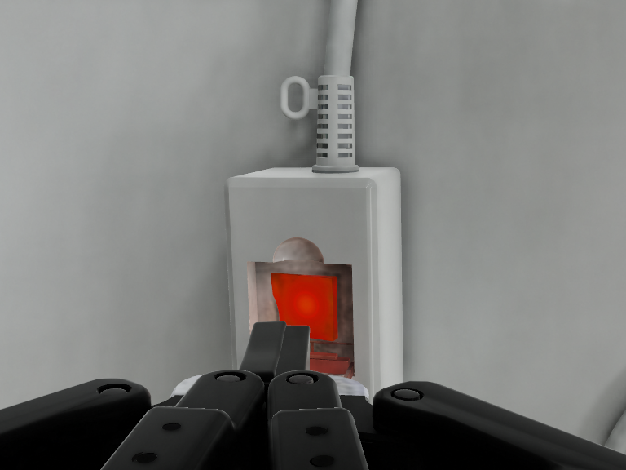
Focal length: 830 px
How far off is point (355, 420) from the power strip cable at (342, 35)? Answer in mm. Format: JSON
Answer: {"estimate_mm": 149}
How far off is point (89, 0) from point (297, 468)? Answer in mm. Format: JSON
Answer: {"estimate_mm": 242}
How far off is point (562, 454) from point (215, 205)? Answer in mm. Format: JSON
Answer: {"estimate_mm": 203}
How far off is point (499, 206) from point (585, 435)? Answer in mm. Format: JSON
Answer: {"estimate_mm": 82}
Answer this for the image: point (562, 454) closer to the camera than the power strip cable at (342, 35)? Format: JSON
Answer: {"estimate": true}
distance from camera to point (355, 420)? Answer in mm. Format: JSON
Answer: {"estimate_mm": 139}
Checking: how far is point (499, 206) from my camera right now? Answer in mm. Format: JSON
Answer: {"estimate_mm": 269}
What is the distance between the camera and point (215, 205)? Answer in mm. Format: JSON
Answer: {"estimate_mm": 299}
